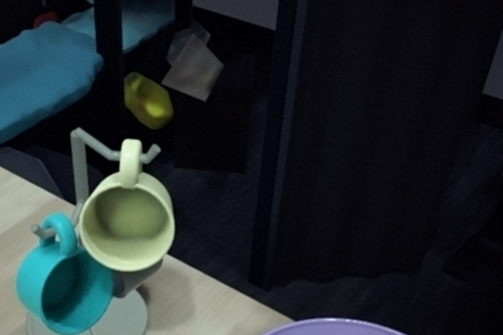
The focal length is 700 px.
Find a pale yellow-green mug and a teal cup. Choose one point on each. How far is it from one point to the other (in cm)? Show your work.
Pale yellow-green mug: at (123, 204), depth ≈ 49.6 cm
Teal cup: at (67, 277), depth ≈ 53.2 cm
Gap across the image ≈ 7.1 cm
Depth gap = 53.2 − 49.6 = 3.6 cm
Total distance = √(gap across the image² + depth gap²) = √(7.1² + 3.6²) = 8.0 cm
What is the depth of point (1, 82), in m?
1.438
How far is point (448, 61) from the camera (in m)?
1.448
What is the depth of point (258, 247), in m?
1.712
